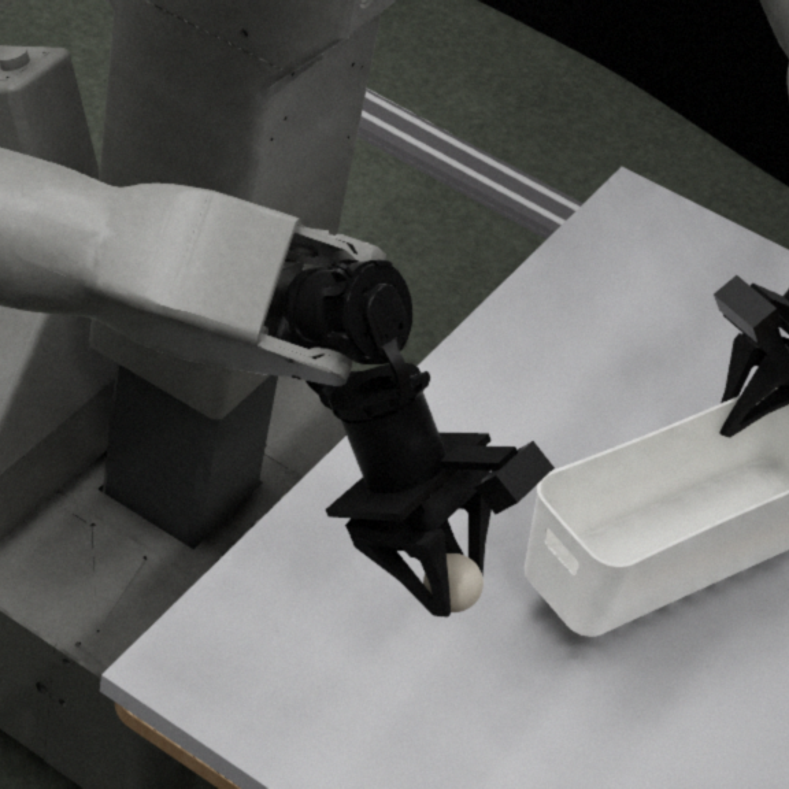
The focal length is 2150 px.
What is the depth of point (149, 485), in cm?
213.9
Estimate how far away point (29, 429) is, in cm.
208.2
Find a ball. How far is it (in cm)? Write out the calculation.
Location: (466, 586)
Edge pixels: (463, 555), (468, 609)
Size in the image = √((468 - 463)² + (609 - 555)²) = 54 px
True size ≈ 3.6 cm
Depth = focal length · true size / size in the image = 2150 · 3.6 / 54 = 143.3 cm
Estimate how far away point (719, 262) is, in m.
1.952
